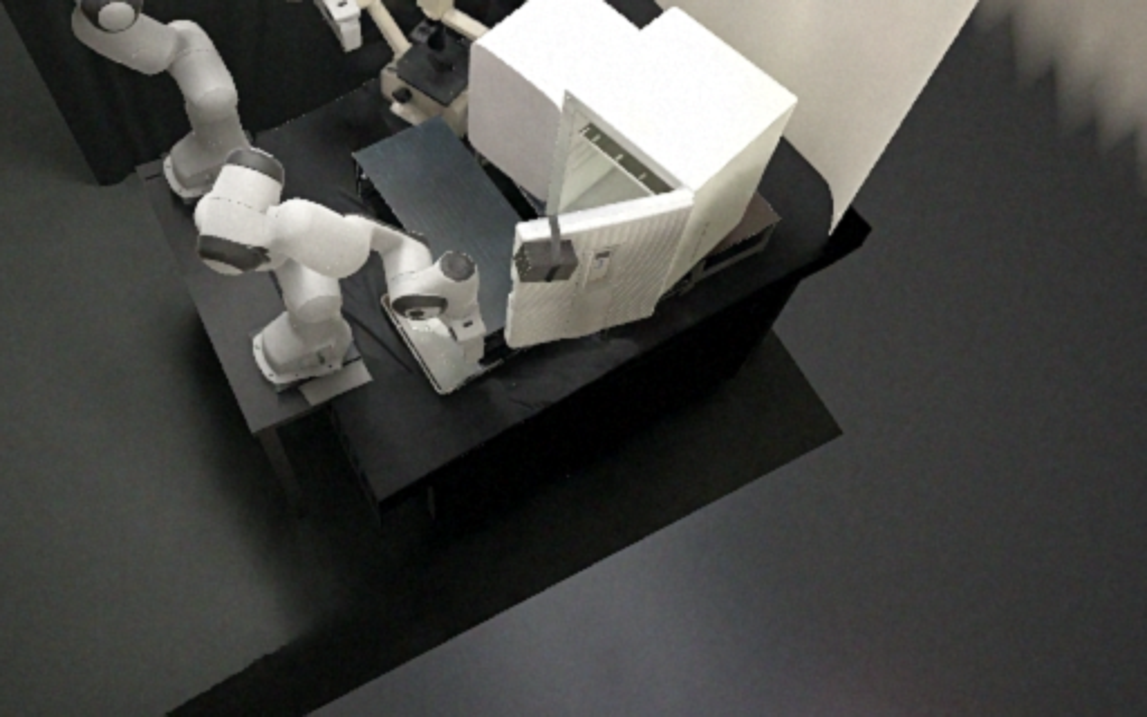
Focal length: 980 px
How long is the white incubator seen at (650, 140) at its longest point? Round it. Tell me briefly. 0.7 m.
